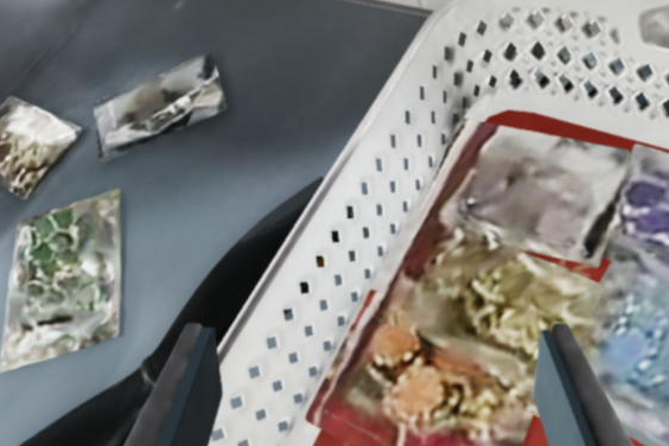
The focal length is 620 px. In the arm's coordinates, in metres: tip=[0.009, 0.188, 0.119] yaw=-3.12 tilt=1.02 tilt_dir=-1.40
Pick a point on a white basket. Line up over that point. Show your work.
White basket: pixel (620, 12)
Going straight down, the gripper lands at: (434, 432)
Gap right in the image ~ 0.092 m
Gap up in the image ~ 0.151 m
Image right, in the arm's axes = (cos(yaw), sin(yaw)) = (cos(-3.12), sin(-3.12)) = (-1.000, -0.022)
Image up, in the arm's axes = (-sin(yaw), cos(yaw)) = (0.022, -1.000)
Move = gap right * image right + gap up * image up = 0.092 * (-1.000, -0.022) + 0.151 * (0.022, -1.000) = (-0.089, -0.153) m
Target = tip + move = (0.009, 0.188) + (-0.089, -0.153) = (-0.080, 0.035) m
Length of the move = sqrt((-0.089)**2 + (-0.153)**2) = 0.177 m
Lined up before the move (within 0.02 m)? 0.177 >= 0.02, so no
